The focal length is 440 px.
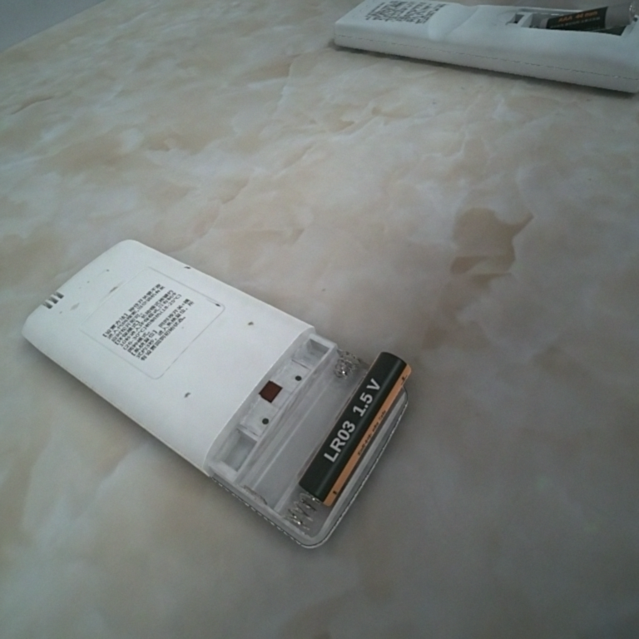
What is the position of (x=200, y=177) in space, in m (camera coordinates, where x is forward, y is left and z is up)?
(0.224, 0.060, 0.072)

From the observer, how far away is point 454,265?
0.556ft

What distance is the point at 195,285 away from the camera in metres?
0.15

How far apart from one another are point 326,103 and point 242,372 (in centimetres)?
19.0

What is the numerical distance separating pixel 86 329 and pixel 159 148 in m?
0.14

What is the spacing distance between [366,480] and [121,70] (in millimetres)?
330

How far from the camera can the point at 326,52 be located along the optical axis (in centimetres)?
29.5

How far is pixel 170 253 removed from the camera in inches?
7.55

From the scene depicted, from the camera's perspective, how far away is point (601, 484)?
11.7 cm

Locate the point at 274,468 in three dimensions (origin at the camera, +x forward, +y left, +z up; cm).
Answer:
(12.4, 1.2, -4.2)

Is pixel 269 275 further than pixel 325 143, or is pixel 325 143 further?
pixel 325 143

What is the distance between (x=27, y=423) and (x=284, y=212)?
0.13m

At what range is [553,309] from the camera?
15.2cm

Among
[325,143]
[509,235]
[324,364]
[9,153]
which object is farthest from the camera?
[9,153]

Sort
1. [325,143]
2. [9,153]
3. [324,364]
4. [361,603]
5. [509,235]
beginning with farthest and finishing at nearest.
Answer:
1. [9,153]
2. [325,143]
3. [509,235]
4. [324,364]
5. [361,603]

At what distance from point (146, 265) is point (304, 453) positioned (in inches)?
3.56

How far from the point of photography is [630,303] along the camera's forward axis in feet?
0.49

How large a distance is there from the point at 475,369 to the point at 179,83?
268 mm

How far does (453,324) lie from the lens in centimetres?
15.3

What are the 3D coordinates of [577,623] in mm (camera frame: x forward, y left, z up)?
(101, -59, -69)

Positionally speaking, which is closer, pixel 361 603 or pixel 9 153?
pixel 361 603

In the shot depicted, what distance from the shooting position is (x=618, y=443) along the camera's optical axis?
0.404ft

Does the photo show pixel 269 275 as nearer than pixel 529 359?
No
